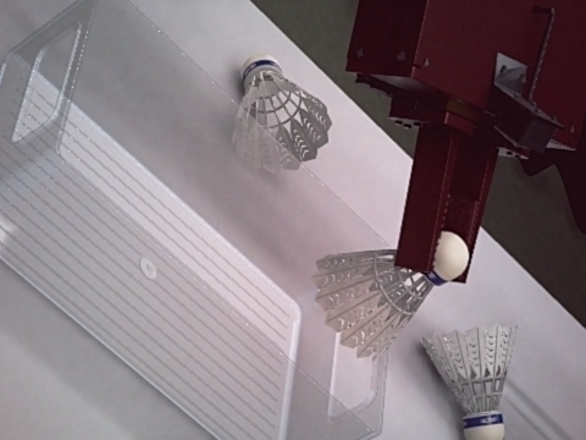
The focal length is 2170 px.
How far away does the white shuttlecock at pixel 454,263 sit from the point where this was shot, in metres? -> 1.13m.
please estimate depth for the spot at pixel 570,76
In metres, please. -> 1.19m.
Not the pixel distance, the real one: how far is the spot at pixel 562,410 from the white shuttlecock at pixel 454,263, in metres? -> 0.42m.
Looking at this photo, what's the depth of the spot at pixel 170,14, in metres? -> 1.36m.
